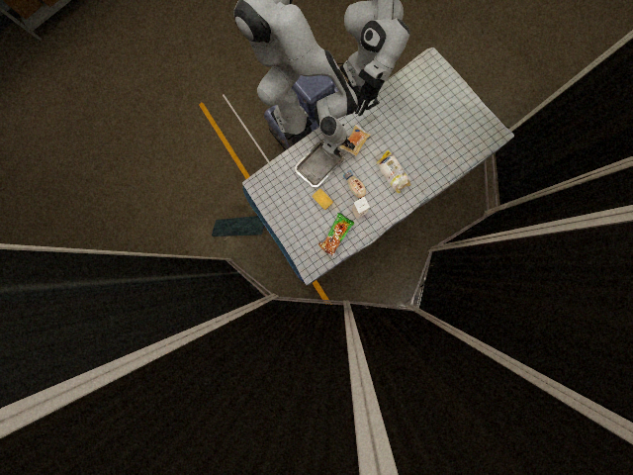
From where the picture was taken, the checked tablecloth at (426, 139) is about 4.3 feet away.
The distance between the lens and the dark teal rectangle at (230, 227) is 6.9 feet.
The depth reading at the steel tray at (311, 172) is 4.4 feet.
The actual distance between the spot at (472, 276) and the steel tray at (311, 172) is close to 3.3 feet.
